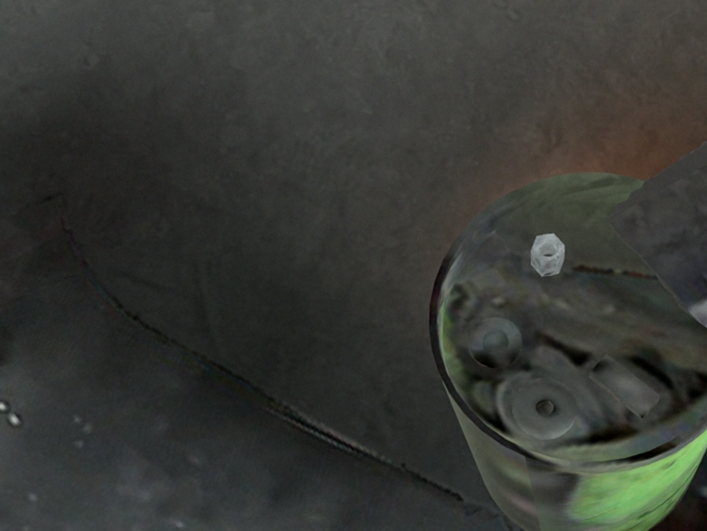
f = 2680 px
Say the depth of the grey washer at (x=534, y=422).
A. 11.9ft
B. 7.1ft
B

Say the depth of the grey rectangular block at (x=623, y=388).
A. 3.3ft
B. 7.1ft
B

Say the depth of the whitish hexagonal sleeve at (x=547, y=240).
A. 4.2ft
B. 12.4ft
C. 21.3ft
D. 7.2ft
D

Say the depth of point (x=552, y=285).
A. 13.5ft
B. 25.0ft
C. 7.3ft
C

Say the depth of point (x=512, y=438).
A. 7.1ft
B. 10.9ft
A

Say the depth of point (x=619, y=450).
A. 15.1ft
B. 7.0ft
B

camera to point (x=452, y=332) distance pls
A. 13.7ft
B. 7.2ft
B

